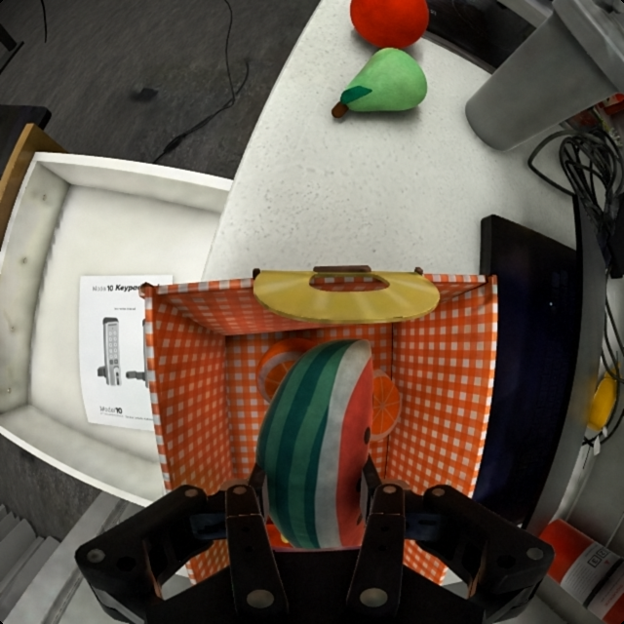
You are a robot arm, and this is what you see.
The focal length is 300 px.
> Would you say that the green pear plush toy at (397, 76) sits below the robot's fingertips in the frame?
no
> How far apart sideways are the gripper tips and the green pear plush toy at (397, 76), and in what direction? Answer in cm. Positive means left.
-7.1
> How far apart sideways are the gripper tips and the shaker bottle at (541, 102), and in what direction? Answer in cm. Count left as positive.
-19.7
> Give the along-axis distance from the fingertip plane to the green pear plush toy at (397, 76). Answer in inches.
1.7
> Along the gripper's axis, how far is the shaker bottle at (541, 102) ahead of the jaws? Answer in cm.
1.2
